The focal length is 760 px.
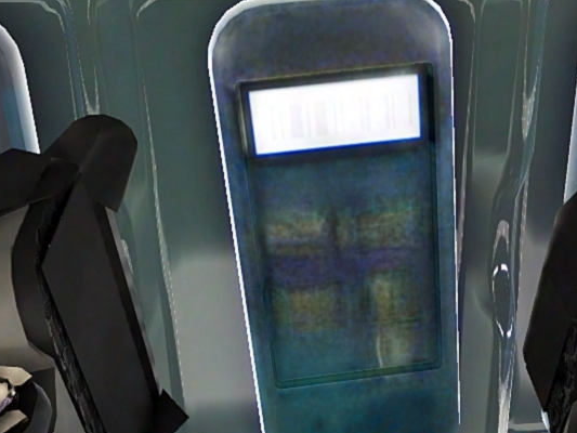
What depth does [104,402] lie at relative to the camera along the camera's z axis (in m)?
0.109

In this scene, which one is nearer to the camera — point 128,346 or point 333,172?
point 128,346

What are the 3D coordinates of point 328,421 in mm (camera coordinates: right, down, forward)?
(10, 53, 198)

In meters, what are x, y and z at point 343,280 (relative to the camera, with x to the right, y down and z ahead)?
(0.014, 0.016, 0.186)

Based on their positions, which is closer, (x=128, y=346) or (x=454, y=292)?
(x=128, y=346)

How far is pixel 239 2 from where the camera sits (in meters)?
0.165

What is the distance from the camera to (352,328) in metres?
0.191

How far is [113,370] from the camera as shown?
11.2cm

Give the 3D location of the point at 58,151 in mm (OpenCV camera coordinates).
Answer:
(-30, -9, 101)

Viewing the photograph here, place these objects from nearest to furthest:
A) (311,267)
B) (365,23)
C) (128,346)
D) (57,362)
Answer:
(57,362)
(128,346)
(365,23)
(311,267)

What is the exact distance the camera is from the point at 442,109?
167 millimetres

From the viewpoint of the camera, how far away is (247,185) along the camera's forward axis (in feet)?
0.566

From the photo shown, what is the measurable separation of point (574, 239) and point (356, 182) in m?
0.072

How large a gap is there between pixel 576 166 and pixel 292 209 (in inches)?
2.70

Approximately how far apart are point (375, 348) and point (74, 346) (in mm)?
109

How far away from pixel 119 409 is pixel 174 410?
1.6 centimetres

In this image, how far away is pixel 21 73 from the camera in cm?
16.5

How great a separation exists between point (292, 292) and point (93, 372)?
0.086 meters

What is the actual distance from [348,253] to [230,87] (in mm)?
49

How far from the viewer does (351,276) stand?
18.6 cm

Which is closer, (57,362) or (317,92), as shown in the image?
(57,362)

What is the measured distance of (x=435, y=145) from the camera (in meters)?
0.171

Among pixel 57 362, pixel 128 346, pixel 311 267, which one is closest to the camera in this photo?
pixel 57 362
